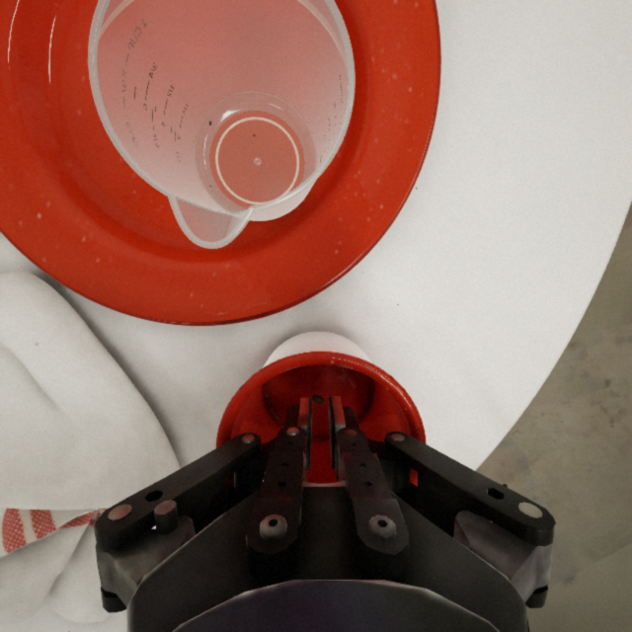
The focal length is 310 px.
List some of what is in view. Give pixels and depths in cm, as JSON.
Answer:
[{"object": "clear plastic measuring cup", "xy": [172, 67], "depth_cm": 13.0}]

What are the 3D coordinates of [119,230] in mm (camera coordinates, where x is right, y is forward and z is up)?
(-115, 181, 50)

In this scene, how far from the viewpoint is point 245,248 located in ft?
0.609

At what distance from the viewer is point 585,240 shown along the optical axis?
0.202 meters

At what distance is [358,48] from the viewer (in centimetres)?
16.7

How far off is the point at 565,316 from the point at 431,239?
0.107 m

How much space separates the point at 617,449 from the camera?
1.025 metres

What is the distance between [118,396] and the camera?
193 millimetres

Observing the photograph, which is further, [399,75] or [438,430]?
[438,430]

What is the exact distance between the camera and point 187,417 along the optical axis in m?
0.217

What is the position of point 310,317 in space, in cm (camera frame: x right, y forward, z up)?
(-0.4, 20.8, -0.1)

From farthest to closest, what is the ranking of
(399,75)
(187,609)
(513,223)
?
(513,223), (399,75), (187,609)

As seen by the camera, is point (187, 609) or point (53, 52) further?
point (53, 52)

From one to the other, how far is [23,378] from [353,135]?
0.247m

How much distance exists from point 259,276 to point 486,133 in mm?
167

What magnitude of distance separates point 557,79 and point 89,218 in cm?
29.0

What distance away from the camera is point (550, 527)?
8.1cm

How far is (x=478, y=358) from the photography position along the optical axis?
0.699 ft
